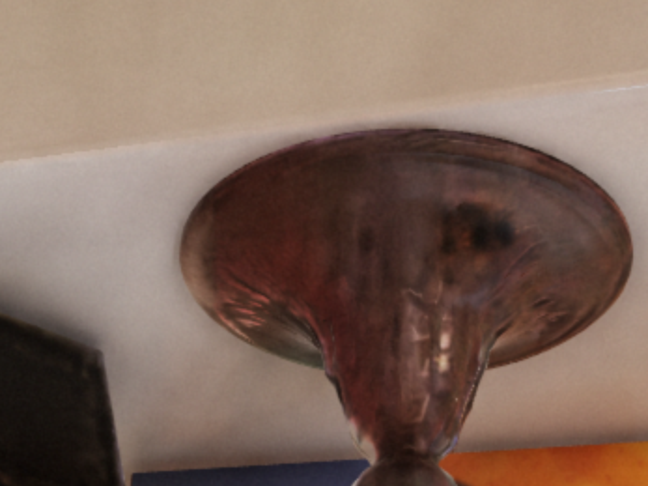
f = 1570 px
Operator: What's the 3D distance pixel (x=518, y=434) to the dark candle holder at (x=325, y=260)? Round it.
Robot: About 0.11 m.
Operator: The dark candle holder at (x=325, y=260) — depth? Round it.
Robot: About 0.32 m.
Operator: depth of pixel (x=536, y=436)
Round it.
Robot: About 0.41 m.
